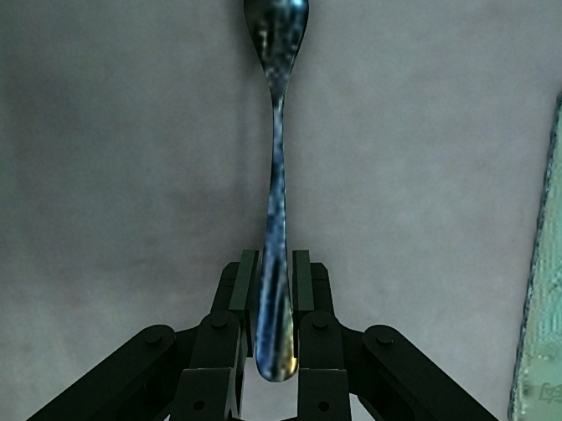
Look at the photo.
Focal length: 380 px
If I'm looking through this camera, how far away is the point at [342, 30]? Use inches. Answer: Its depth is about 6.0 in.
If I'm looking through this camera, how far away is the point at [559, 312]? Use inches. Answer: Its depth is about 6.8 in.
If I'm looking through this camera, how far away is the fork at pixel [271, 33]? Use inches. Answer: Its depth is about 5.5 in.
